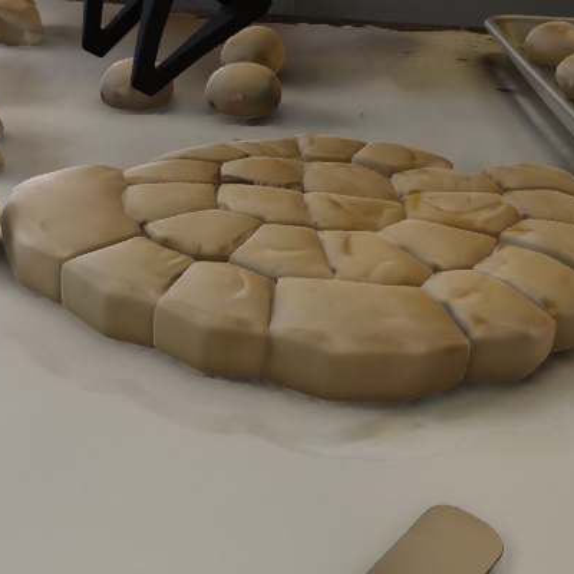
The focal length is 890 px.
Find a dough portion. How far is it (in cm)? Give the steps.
Pixel: (313, 340)
Endpoints: (268, 335), (469, 352)
Apparent size = √((469 - 268)² + (352 - 335)²) = 202 px
Physical size ≈ 8.2 cm
Distance from the camera = focal length × physical size / apparent size = 890 × 8.2 / 202 = 36.1 cm
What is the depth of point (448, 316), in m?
0.37
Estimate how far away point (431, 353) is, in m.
0.35
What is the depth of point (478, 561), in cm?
28.7
